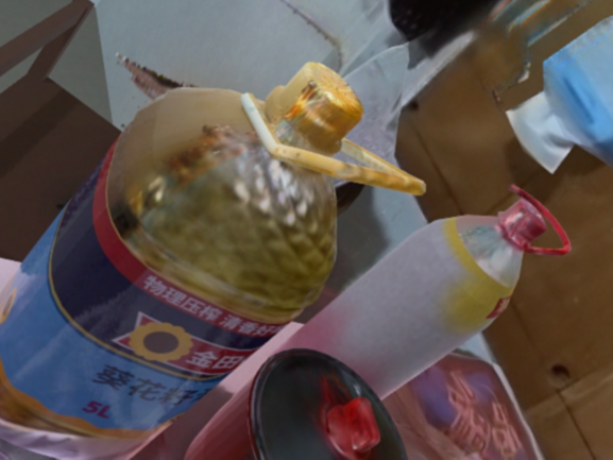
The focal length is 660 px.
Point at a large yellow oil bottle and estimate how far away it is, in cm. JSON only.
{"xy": [145, 308], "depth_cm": 37.8}
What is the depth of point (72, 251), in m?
0.39
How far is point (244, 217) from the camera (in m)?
0.36
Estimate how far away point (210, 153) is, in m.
0.36
